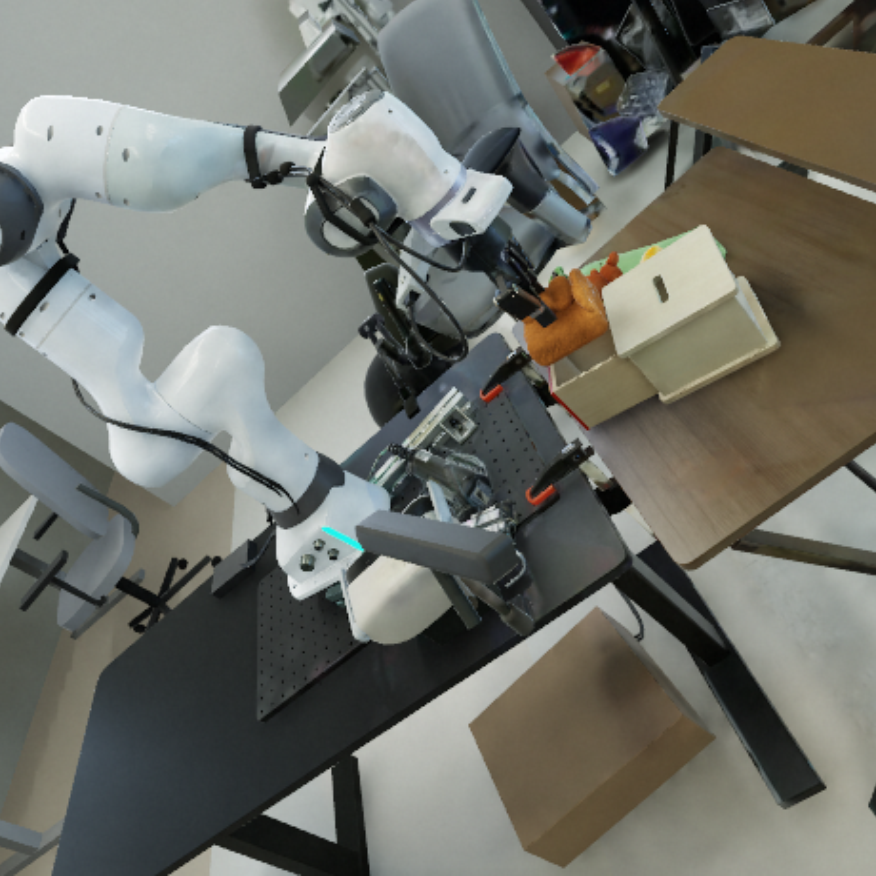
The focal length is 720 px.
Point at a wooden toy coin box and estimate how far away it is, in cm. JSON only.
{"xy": [678, 347], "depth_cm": 88.0}
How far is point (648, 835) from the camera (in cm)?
134.6
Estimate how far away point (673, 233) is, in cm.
113.6
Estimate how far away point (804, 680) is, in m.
1.303
